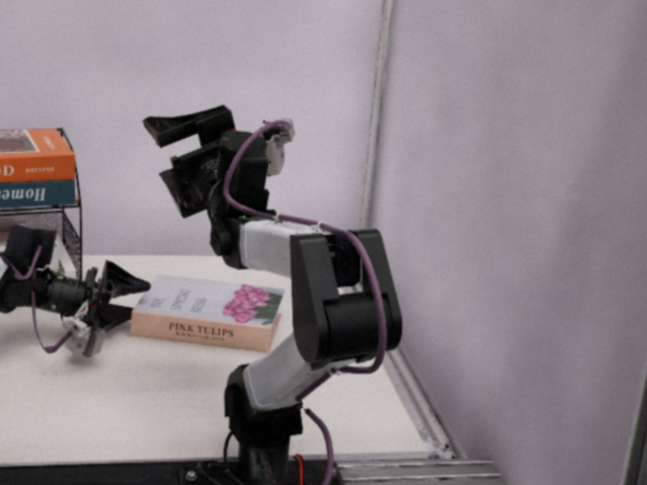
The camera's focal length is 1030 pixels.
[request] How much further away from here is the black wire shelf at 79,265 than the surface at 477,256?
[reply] 1.0 feet
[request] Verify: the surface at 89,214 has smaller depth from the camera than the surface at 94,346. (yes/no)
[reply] no
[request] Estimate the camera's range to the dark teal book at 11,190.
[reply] 5.2 feet
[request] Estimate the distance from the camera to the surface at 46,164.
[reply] 5.3 feet
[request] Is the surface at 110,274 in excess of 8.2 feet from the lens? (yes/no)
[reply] no
